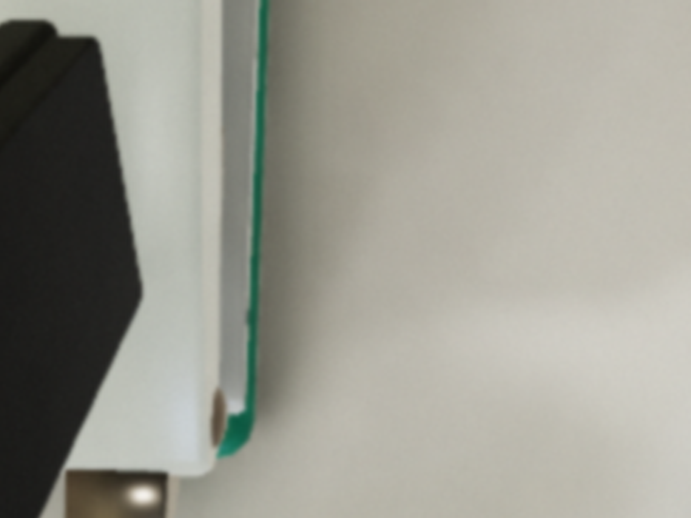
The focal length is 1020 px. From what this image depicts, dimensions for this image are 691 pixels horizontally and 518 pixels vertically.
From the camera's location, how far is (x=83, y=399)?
2.78 inches

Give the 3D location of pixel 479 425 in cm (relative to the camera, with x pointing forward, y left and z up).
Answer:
(13.9, -1.8, -2.2)

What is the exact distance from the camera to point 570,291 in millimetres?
139

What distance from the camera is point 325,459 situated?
139 millimetres

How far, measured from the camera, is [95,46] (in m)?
0.071

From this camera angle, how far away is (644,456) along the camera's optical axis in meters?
0.140

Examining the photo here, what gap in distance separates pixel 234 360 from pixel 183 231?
0.102 feet

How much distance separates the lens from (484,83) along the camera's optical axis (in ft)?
0.449

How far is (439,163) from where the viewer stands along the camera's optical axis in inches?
5.41

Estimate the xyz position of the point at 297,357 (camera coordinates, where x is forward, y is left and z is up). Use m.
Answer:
(0.138, 0.006, -0.013)

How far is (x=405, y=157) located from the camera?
137mm

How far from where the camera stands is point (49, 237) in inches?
2.51

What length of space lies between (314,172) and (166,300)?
39 millimetres

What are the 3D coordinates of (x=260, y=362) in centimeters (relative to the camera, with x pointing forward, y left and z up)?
(13.8, 1.1, -1.4)

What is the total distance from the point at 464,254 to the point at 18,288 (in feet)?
0.281
